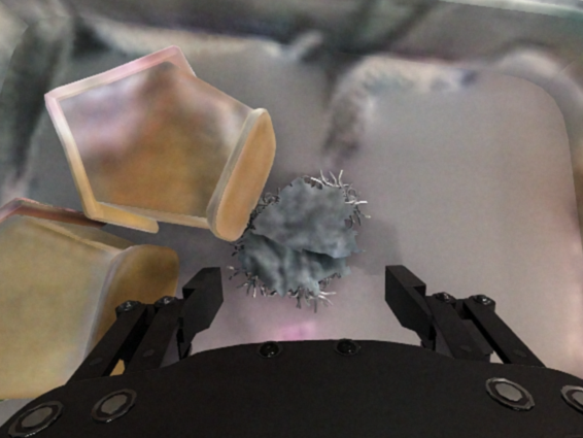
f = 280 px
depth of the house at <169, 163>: 10 cm
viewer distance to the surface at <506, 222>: 14 cm
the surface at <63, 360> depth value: 9 cm
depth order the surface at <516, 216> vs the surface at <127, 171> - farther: the surface at <516, 216>
